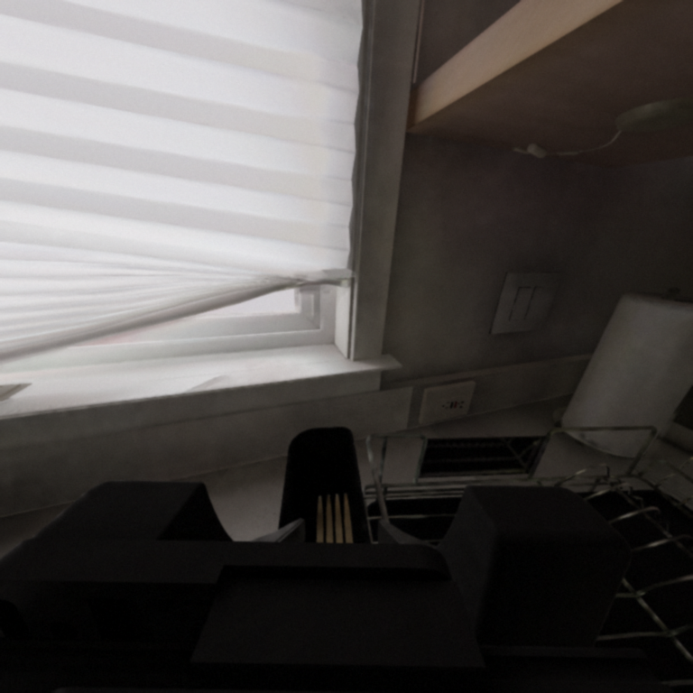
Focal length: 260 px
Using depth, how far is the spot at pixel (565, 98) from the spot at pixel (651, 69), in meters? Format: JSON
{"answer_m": 0.06}
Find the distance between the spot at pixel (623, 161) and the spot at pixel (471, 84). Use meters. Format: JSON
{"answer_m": 0.39}
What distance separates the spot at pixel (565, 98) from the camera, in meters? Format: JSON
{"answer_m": 0.25}
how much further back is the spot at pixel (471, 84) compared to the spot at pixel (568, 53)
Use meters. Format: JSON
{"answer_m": 0.05}
